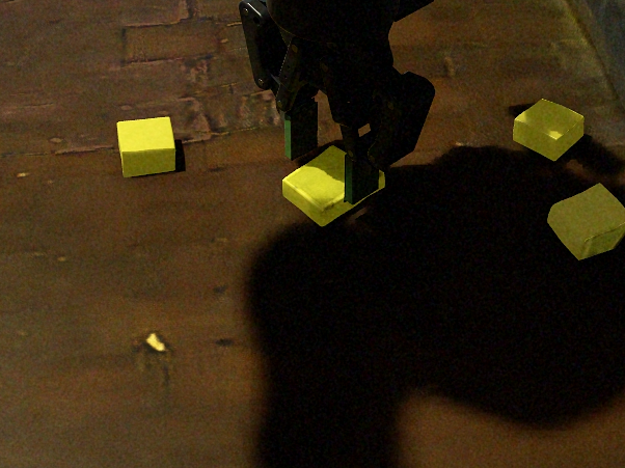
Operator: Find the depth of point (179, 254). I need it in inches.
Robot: 29.8
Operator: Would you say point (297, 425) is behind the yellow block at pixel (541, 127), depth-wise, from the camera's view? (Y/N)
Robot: N.
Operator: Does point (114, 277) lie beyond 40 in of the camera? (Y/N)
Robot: N.
